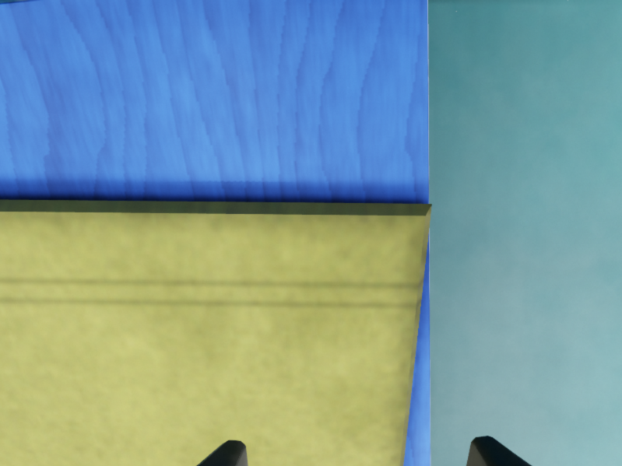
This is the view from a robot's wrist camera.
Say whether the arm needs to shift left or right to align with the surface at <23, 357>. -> Left.
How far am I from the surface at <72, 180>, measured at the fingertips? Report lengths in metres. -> 0.066 m.
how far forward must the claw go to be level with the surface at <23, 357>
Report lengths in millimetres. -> 16 mm.
